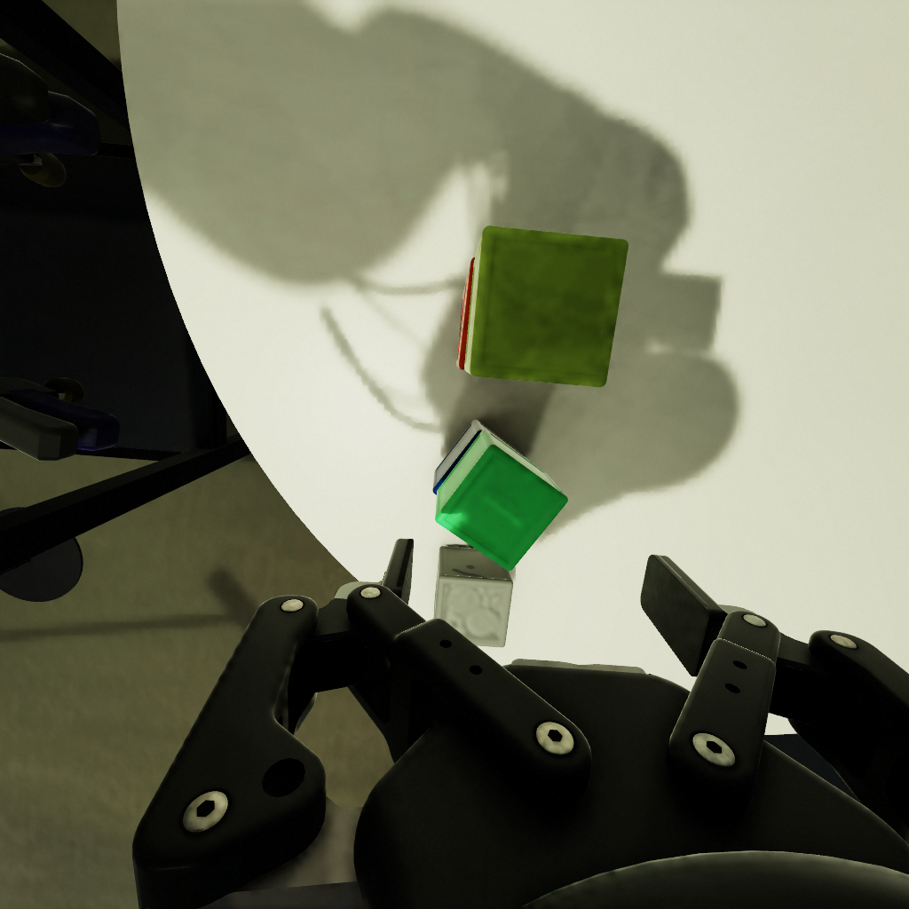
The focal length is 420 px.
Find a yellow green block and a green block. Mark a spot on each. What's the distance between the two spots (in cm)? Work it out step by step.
Yellow green block: at (573, 281), depth ≈ 15.3 cm
Green block: at (512, 517), depth ≈ 22.8 cm
Offset across the image ≈ 9.7 cm
Depth offset = 22.8 − 15.3 = 7.5 cm
Distance = √(offset across the image² + depth offset²) = √(9.7² + 7.5²) = 12.3 cm
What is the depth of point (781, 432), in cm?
33.0
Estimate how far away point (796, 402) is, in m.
0.325
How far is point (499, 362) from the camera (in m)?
0.159
